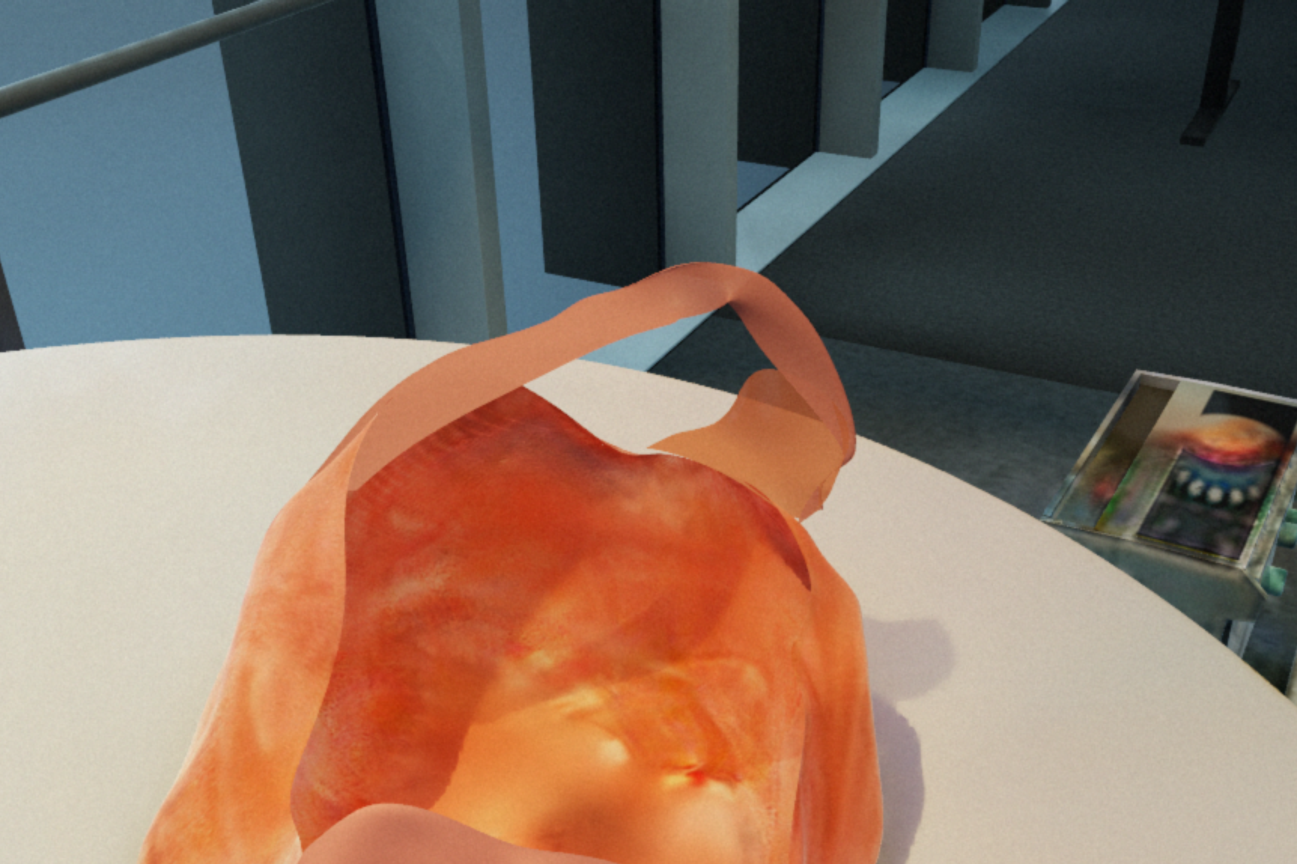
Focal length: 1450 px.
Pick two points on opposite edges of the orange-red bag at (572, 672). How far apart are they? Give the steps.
True size ≈ 17.7 cm
Edge pixels: (220, 672), (869, 672)
Size in pixels = 869 - 220 = 649 px
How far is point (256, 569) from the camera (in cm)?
42.0
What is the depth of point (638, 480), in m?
0.48
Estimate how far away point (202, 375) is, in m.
0.69
